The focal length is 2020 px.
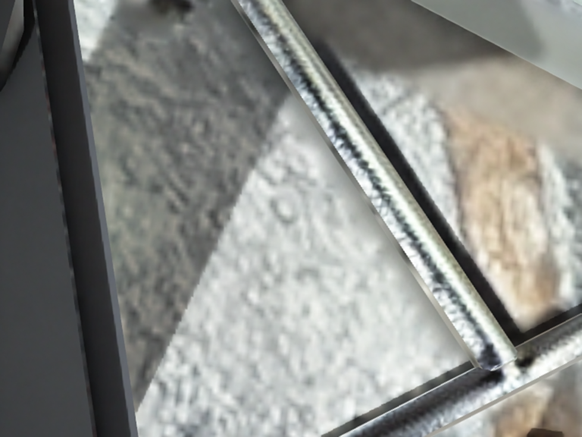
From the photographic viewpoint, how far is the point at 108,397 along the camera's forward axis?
0.817ft

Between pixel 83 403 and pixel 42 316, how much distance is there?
0.039ft

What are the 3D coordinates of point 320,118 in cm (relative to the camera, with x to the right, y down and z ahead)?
(0.9, -2.9, 59.0)

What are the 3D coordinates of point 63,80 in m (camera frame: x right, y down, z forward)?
(-0.029, -0.018, 0.262)

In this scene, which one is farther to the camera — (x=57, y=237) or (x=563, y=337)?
(x=563, y=337)

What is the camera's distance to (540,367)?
0.571 metres

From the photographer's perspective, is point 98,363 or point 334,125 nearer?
point 98,363

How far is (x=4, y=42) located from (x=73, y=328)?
0.116 feet

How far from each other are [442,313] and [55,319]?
0.343 m

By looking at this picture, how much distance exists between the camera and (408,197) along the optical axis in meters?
0.583

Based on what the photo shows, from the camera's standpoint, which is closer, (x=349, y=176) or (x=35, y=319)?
(x=35, y=319)

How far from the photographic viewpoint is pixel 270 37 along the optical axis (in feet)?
1.953

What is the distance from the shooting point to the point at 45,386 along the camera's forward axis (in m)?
0.239

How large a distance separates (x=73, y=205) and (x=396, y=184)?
0.332 metres

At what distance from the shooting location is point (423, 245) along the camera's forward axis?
0.578 meters

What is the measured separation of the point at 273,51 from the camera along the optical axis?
0.595m

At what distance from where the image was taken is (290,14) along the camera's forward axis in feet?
1.966

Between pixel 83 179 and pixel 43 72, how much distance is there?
1.4cm

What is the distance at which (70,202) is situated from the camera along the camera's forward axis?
0.257 metres

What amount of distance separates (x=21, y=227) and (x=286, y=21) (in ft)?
1.174

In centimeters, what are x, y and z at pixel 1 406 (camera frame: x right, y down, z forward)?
(-3.4, 2.2, 23.8)
